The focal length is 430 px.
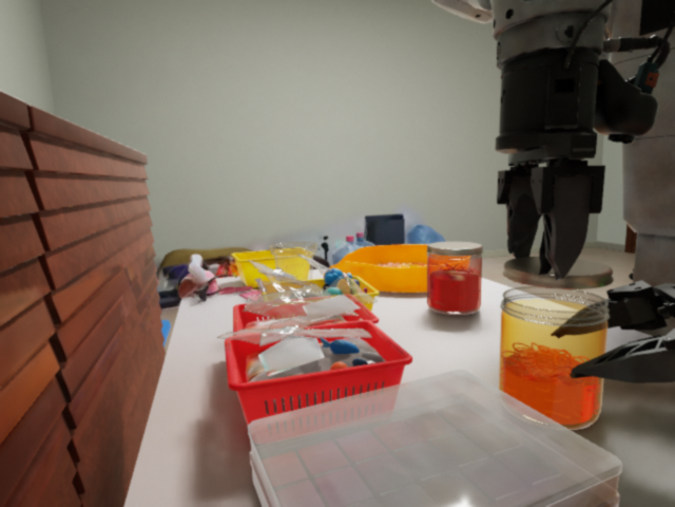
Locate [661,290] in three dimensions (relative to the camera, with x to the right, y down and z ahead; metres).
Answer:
(0.290, 0.034, 0.387)

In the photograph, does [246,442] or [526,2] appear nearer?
[526,2]

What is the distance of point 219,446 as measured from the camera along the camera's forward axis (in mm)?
346

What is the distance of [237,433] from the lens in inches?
14.27

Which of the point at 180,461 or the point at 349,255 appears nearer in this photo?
the point at 180,461

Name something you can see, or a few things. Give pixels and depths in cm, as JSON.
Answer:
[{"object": "glass jar", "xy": [448, 284], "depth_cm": 64.5}, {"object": "blue toy fish", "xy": [339, 348], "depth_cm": 38.3}]

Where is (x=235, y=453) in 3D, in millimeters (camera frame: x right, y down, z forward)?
(-79, 155, 335)

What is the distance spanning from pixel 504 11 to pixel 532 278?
0.664 ft

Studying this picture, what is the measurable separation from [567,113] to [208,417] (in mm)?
383

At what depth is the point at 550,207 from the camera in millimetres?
294

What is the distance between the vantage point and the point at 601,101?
1.084 feet

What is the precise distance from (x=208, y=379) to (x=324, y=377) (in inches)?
7.30

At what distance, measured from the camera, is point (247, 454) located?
33.4cm

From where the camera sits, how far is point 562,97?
0.309 m

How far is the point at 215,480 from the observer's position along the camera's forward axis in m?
0.306

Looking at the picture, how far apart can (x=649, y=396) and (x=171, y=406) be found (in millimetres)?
448

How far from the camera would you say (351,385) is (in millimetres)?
351
